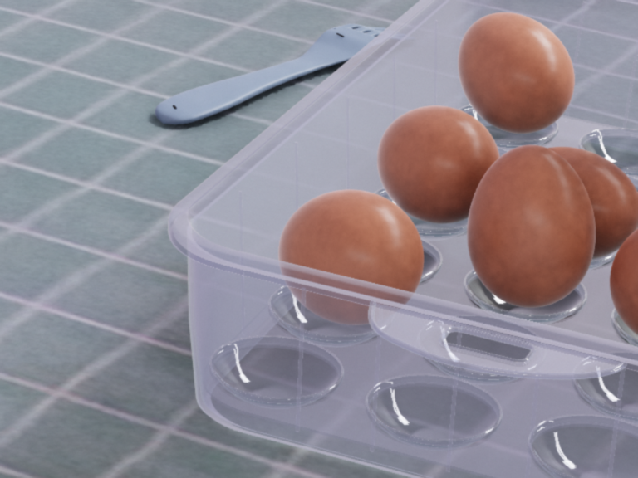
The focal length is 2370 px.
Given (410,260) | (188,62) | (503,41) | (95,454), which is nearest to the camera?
(95,454)

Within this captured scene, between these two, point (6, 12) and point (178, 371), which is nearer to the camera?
point (178, 371)

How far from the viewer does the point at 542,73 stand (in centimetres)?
91.1

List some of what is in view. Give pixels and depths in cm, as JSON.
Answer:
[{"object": "brown egg", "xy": [516, 87], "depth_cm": 91.1}, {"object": "blue fork", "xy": [170, 111], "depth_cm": 94.5}]

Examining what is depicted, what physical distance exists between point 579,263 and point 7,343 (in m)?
0.190

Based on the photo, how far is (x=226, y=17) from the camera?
3.496 feet

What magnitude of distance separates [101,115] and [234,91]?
0.056 metres

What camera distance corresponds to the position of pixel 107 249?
0.836m

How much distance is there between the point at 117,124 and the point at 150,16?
0.426 ft

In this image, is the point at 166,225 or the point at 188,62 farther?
the point at 188,62

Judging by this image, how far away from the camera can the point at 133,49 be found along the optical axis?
102.0 cm

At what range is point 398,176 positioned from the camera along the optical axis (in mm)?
839

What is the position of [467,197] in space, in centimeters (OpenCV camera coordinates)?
(5.2, -1.5, 83.5)

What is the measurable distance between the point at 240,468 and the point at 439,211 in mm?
168

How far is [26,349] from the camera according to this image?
0.763 metres

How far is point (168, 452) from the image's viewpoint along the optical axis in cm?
71.0

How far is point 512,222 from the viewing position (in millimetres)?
778

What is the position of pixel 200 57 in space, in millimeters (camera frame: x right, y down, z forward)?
(-51, -78, 1017)
